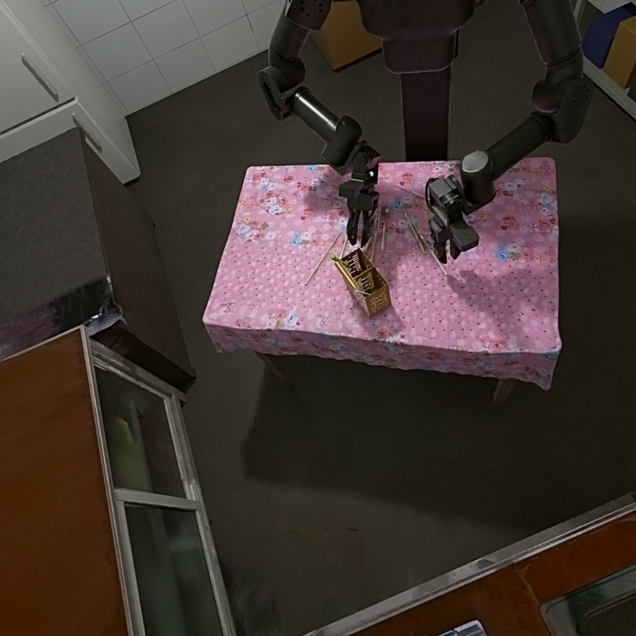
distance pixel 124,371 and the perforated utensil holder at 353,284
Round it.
3 ft
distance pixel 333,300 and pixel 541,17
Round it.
3 ft
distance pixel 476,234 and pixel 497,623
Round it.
3 ft
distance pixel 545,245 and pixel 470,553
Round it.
4 ft
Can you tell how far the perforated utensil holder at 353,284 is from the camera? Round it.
4 ft
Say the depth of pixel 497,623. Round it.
3 ft
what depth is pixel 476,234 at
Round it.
4 ft
